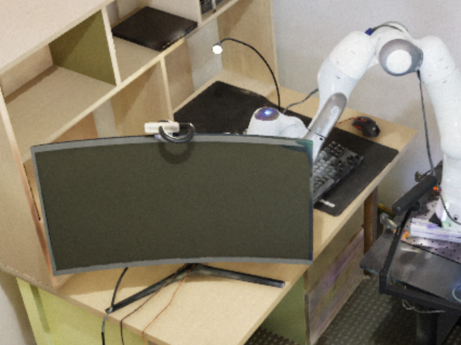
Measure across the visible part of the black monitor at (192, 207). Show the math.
Actual size ≈ 72.1 cm
Endpoints: (45, 230), (313, 190)
Apparent size = √((313 - 45)² + (230 - 190)²) = 271 px
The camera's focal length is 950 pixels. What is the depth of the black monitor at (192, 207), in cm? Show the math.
Depth = focal length × actual size / apparent size = 950 × 72.1 / 271 = 252.7 cm
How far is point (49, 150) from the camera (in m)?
2.408
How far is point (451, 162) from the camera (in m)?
2.825
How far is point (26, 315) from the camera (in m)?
3.130
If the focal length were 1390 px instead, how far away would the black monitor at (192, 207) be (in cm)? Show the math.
Depth = focal length × actual size / apparent size = 1390 × 72.1 / 271 = 369.8 cm
